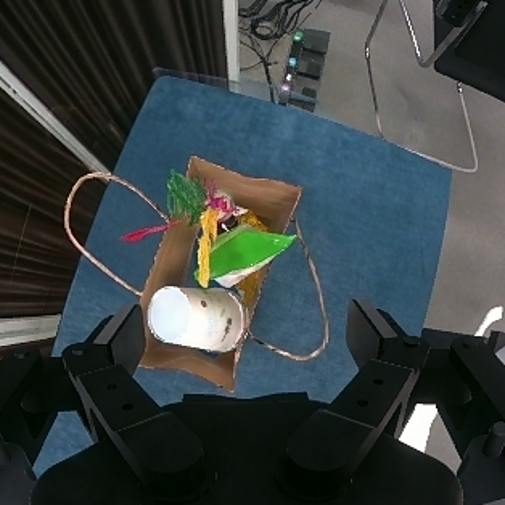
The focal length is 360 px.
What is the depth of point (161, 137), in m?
0.632
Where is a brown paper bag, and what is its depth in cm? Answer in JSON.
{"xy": [163, 356], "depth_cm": 36.1}
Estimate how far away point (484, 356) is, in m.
0.080
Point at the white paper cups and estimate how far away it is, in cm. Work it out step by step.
Location: (219, 307)
Opposite edges: (197, 347), (199, 287)
Size in pixels = sqrt((199 - 197)^2 + (347 - 287)^2) = 60 px
Real size: about 5.8 cm
Distance = focal length * real size / size in pixels = 360 * 5.8 / 60 = 34.8 cm
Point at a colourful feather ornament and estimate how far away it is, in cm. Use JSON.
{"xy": [201, 203], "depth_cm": 34.5}
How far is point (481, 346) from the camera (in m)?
0.085
